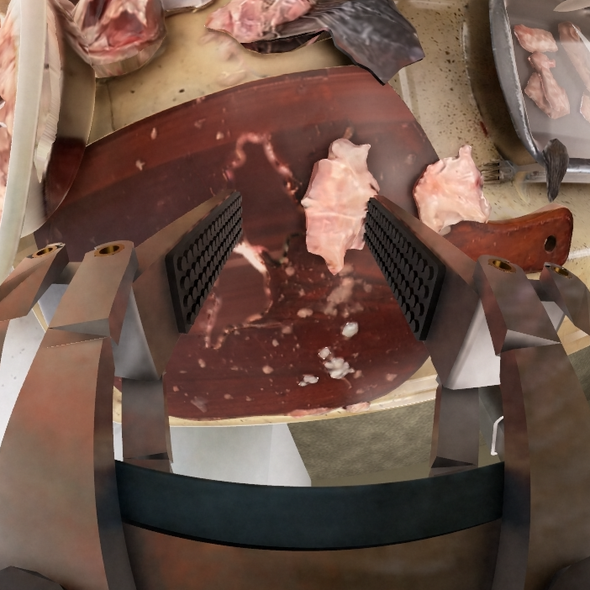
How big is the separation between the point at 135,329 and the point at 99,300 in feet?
0.06

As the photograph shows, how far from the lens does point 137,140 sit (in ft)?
0.53

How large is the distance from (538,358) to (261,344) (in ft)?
0.73

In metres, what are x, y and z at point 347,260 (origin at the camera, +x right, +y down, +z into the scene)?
(0.036, -0.024, 0.200)

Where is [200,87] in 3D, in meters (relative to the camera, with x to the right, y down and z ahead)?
(-0.066, -0.140, 0.163)

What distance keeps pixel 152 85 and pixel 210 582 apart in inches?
9.54

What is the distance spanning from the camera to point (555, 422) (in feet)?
0.06

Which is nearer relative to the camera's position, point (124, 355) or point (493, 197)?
point (124, 355)

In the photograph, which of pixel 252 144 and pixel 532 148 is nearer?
pixel 252 144

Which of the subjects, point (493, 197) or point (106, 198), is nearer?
point (106, 198)

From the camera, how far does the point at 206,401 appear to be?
0.910ft

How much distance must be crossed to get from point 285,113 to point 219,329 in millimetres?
164

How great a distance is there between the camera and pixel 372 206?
111mm

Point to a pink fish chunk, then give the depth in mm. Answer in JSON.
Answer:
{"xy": [435, 194], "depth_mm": 163}

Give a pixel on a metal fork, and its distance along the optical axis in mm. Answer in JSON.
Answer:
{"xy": [508, 167], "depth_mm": 262}

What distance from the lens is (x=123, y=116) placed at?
0.558ft

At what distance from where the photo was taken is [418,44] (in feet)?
0.41

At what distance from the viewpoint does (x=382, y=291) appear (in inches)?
8.30

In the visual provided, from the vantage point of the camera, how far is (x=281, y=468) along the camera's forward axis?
1376 millimetres
